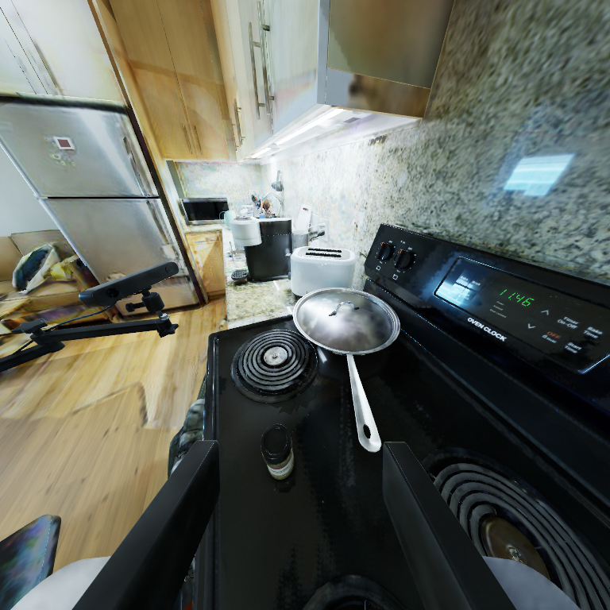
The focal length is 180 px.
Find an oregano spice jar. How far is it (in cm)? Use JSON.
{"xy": [287, 468], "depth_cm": 28.0}
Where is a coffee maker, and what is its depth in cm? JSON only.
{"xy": [272, 250], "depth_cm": 89.8}
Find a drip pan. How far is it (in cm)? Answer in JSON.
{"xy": [440, 457], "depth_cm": 32.0}
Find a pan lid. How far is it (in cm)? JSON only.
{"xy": [357, 320], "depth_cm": 52.3}
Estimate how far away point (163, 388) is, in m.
1.391
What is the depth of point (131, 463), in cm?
102.9
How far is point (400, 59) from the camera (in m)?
0.381
